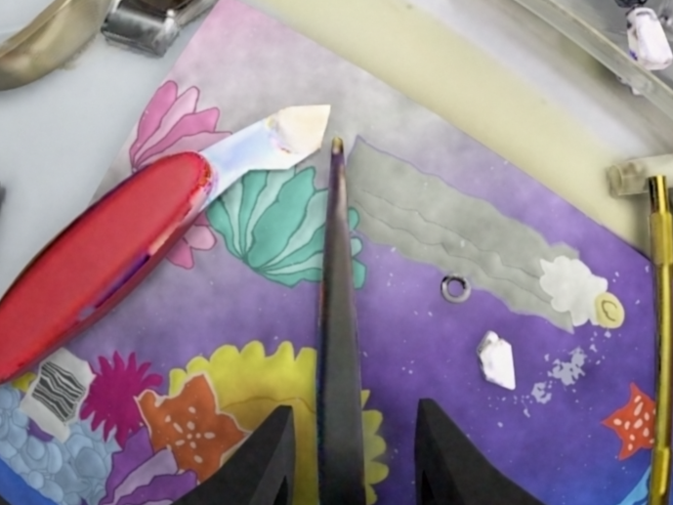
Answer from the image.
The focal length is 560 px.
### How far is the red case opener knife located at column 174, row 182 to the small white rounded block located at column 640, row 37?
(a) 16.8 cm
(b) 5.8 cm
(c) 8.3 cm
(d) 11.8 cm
(d) 11.8 cm

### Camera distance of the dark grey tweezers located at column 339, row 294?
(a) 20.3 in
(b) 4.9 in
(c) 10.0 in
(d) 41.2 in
(b) 4.9 in

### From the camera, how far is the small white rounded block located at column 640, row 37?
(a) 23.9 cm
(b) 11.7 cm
(b) 11.7 cm

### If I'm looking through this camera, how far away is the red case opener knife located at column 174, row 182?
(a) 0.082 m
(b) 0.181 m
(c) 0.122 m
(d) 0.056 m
(c) 0.122 m

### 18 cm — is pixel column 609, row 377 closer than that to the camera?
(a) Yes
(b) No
(a) Yes

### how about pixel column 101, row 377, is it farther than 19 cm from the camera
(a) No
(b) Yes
(a) No

